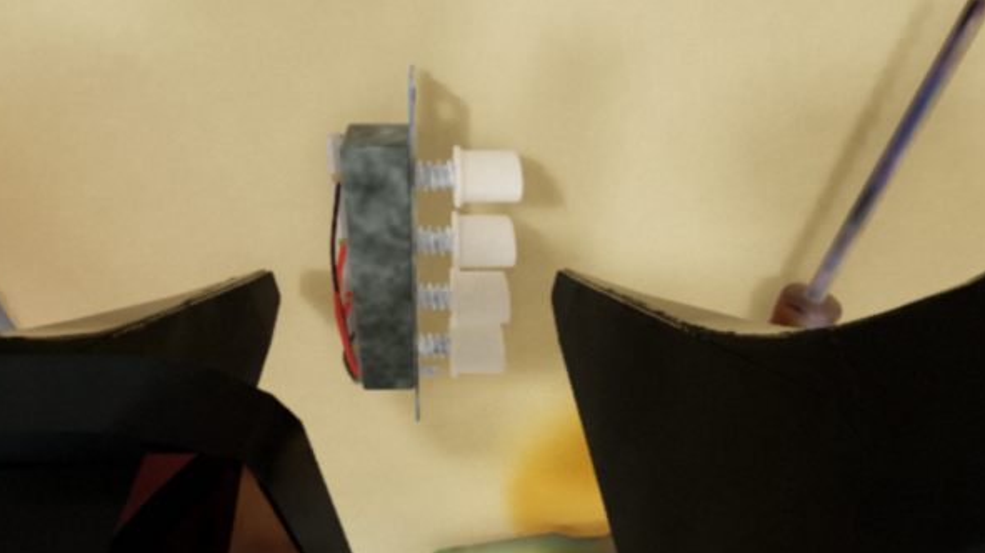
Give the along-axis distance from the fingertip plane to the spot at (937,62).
About 1.1 centimetres, forward only.

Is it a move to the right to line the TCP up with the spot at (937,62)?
Yes

